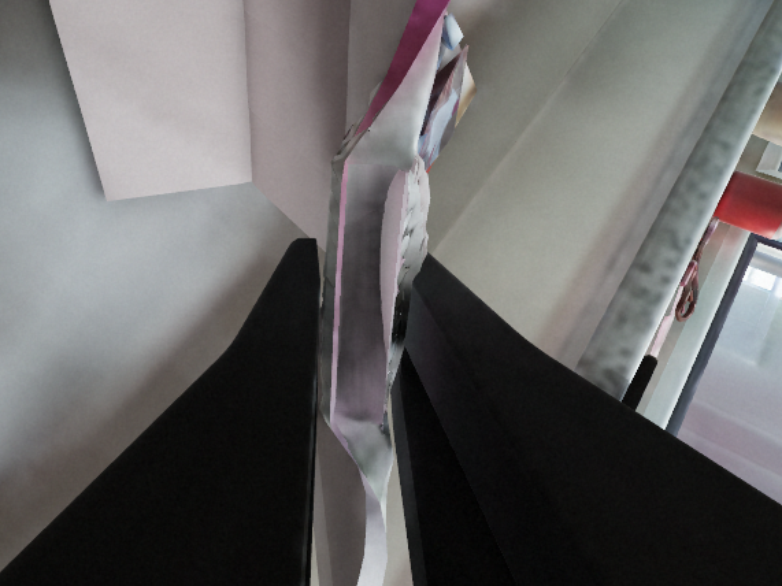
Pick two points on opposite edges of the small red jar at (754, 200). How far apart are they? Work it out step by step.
Physical size ≈ 5.0 cm
Opposite edges: (744, 229), (763, 178)
Size in pixels = √((763 - 744)² + (229 - 178)²) = 54 px
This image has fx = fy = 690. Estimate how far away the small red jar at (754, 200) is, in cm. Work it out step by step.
Depth = focal length · physical size / size in pixels = 690 · 5.0 / 54 = 63.9 cm
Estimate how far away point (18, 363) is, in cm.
24.0
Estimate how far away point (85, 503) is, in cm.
4.1
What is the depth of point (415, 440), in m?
0.08
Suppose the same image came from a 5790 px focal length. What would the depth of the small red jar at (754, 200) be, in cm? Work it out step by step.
Depth = focal length · physical size / size in pixels = 5790 · 5.0 / 54 = 536.1 cm
